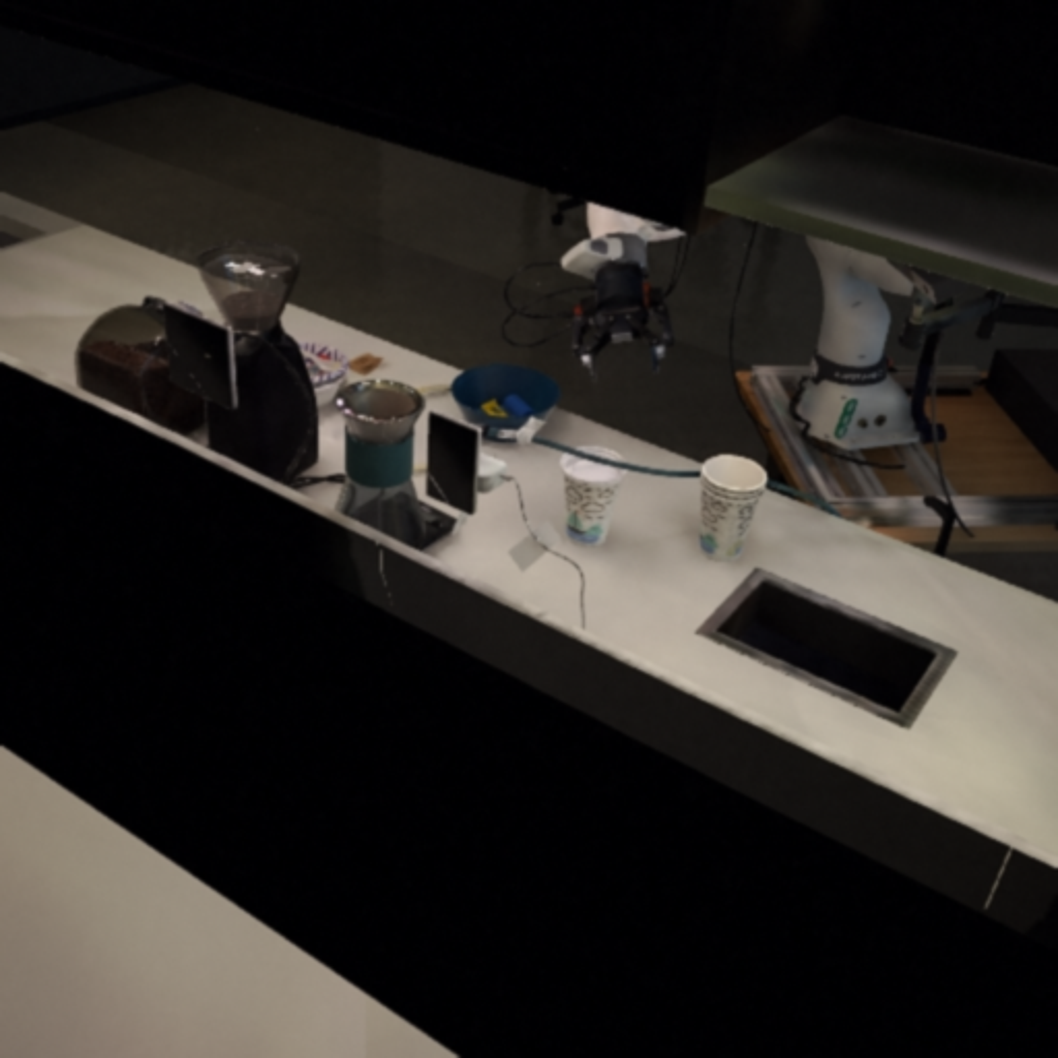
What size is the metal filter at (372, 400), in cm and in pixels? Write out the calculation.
True span ~ 10.7 cm
Edges: (337, 400), (421, 400)
Span in pixels = 421 - 337 = 84 px
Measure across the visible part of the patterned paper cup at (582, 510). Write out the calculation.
True span ~ 6.9 cm
Edges: (564, 510), (613, 510)
Span in pixels = 613 - 564 = 49 px
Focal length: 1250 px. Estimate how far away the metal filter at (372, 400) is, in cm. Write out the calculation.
Depth = focal length * true span / span in pixels = 1250 * 10.7 / 84 = 159.2 cm
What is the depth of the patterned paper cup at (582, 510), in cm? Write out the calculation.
Depth = focal length * true span / span in pixels = 1250 * 6.9 / 49 = 176.0 cm
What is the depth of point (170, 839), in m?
2.307
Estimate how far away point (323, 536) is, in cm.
164.0
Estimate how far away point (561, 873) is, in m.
1.681
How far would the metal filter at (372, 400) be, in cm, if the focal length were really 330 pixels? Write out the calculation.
Depth = focal length * true span / span in pixels = 330 * 10.7 / 84 = 42.0 cm
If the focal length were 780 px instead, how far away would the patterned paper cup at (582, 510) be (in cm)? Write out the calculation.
Depth = focal length * true span / span in pixels = 780 * 6.9 / 49 = 109.8 cm
